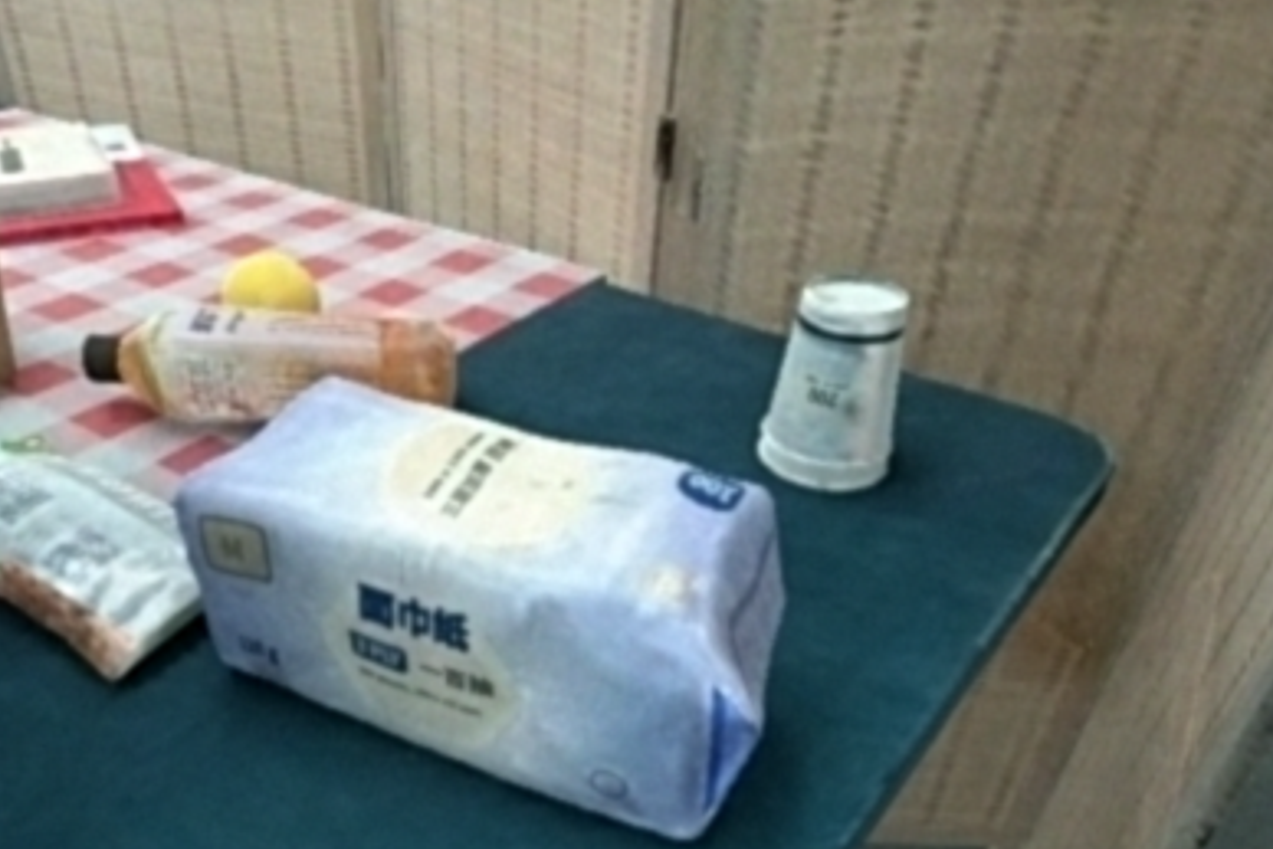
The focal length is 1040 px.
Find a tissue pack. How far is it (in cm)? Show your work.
Pixel: (500, 653)
Edge pixels: (174, 497), (767, 677)
Apparent size = sqrt((767 - 174)^2 + (677 - 497)^2) = 620 px
Real size: about 22.5 cm
Depth = focal length * real size / apparent size = 1040 * 22.5 / 620 = 37.7 cm
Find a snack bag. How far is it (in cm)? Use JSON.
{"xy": [41, 549], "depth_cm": 46.3}
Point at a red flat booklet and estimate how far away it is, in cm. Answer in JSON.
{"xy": [142, 201], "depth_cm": 89.8}
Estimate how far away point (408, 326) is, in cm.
60.4
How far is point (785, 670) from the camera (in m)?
0.46
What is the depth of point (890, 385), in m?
0.56
